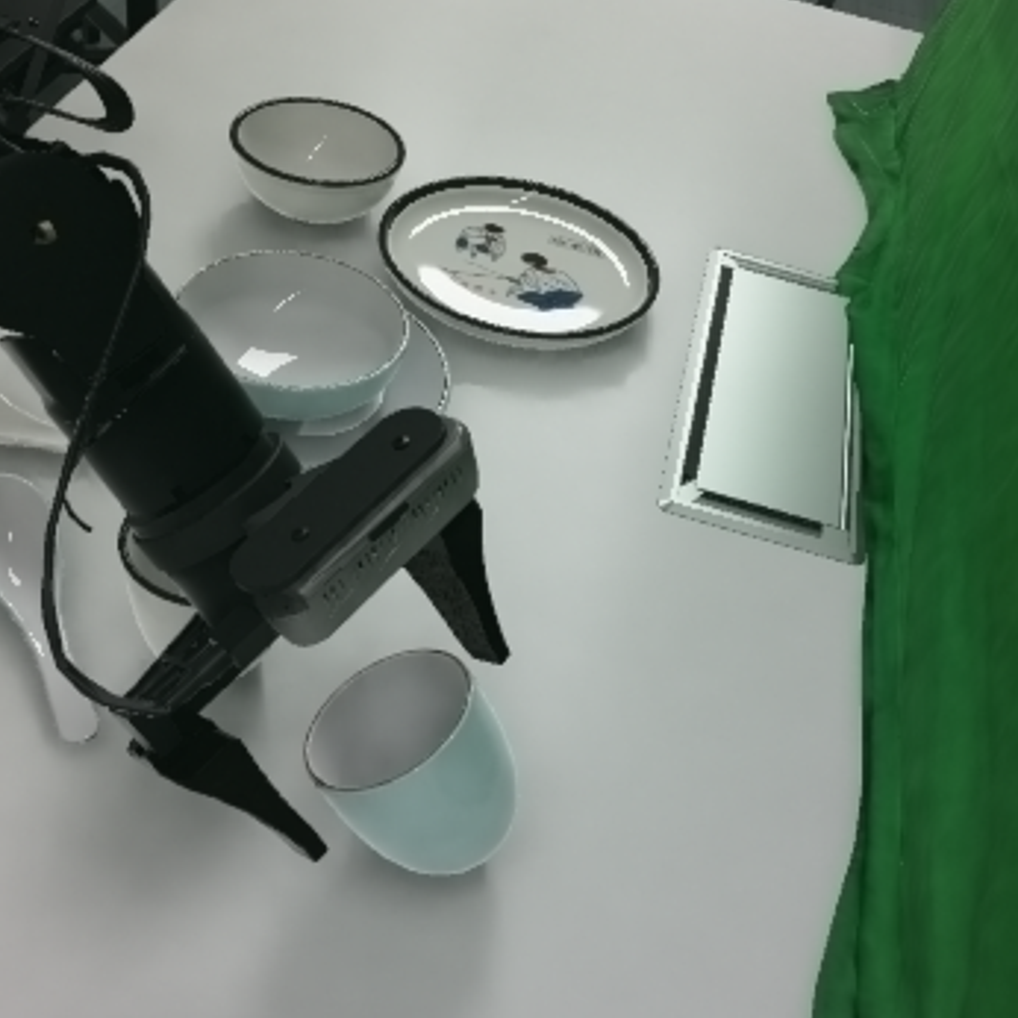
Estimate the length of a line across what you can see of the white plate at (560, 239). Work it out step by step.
Real size ≈ 18.4 cm
Opposite edges: (379, 228), (655, 297)
Apparent size = √((655 − 379)² + (297 − 228)²) = 284 px
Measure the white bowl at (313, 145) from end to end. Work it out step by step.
Real size ≈ 10.9 cm
Opposite edges: (235, 161), (405, 161)
Apparent size = 405 − 235 = 170 px
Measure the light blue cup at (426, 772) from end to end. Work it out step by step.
Real size ≈ 9.0 cm
Opposite edges: (353, 677), (490, 854)
Apparent size = √((490 − 353)² + (854 − 677)²) = 224 px
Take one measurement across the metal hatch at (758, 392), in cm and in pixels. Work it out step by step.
Real size ≈ 9.7 cm
Opposite edges: (700, 381), (849, 410)
Apparent size = √((849 − 700)² + (410 − 381)²) = 152 px
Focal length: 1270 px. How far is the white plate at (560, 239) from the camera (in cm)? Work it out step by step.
Depth = focal length × real size ÷ apparent size = 1270 × 18.4 ÷ 284 = 82.3 cm
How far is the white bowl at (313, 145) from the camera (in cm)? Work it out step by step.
Depth = focal length × real size ÷ apparent size = 1270 × 10.9 ÷ 170 = 81.4 cm
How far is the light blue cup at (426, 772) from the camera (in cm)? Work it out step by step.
Depth = focal length × real size ÷ apparent size = 1270 × 9.0 ÷ 224 = 51.0 cm
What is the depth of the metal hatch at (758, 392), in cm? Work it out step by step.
Depth = focal length × real size ÷ apparent size = 1270 × 9.7 ÷ 152 = 81.0 cm
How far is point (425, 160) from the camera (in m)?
0.945
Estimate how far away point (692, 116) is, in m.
1.079
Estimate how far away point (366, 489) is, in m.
0.384
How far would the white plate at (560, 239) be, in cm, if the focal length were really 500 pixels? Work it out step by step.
Depth = focal length × real size ÷ apparent size = 500 × 18.4 ÷ 284 = 32.4 cm
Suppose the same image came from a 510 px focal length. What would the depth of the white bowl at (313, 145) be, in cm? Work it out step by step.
Depth = focal length × real size ÷ apparent size = 510 × 10.9 ÷ 170 = 32.7 cm
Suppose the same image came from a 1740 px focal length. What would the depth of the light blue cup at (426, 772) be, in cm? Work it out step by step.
Depth = focal length × real size ÷ apparent size = 1740 × 9.0 ÷ 224 = 69.9 cm
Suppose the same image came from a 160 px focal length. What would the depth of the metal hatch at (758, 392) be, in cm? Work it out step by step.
Depth = focal length × real size ÷ apparent size = 160 × 9.7 ÷ 152 = 10.2 cm
